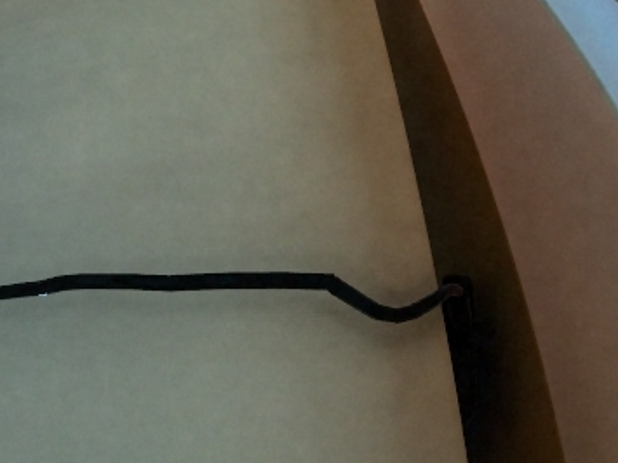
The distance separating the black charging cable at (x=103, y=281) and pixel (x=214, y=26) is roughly 0.15m.
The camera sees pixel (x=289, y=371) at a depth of 0.12m.
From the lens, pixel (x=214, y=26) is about 0.20m away.
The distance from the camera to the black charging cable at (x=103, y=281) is 0.10m.
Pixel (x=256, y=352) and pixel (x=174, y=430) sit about 0.03m from each other.
